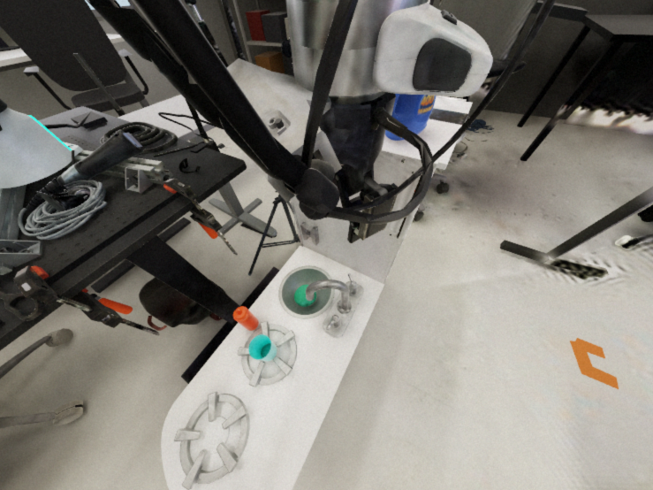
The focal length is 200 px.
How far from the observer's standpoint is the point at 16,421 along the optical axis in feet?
2.23

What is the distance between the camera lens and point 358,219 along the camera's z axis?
0.11 meters

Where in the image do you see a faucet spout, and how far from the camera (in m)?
(314, 287), 0.417 m

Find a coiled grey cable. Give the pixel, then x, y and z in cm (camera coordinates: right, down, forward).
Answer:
(91, 203), at (-48.6, -8.4, 40.9)

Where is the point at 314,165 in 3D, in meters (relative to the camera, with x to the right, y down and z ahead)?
(-0.006, -0.039, 0.098)

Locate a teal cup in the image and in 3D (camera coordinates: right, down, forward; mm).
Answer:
(258, 349), at (-160, 247, 461)

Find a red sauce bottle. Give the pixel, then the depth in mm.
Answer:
(242, 317), 448 mm

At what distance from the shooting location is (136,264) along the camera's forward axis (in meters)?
0.47

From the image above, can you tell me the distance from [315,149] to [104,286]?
63.28 inches

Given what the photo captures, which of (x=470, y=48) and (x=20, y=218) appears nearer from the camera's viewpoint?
(x=470, y=48)

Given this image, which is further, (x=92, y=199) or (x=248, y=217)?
(x=248, y=217)

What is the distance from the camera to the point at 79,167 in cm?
41.8

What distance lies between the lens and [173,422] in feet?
1.35

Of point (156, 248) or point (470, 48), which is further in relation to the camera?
point (156, 248)

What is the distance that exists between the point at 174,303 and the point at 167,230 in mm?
791

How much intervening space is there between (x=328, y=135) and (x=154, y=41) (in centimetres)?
11.4

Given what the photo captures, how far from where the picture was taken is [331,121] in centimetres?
15.4

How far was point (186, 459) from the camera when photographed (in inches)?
14.61

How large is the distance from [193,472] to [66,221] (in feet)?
1.75

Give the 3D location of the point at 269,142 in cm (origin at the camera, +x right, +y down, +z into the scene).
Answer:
(-1.8, -3.1, 6.2)

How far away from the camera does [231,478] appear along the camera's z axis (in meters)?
0.36
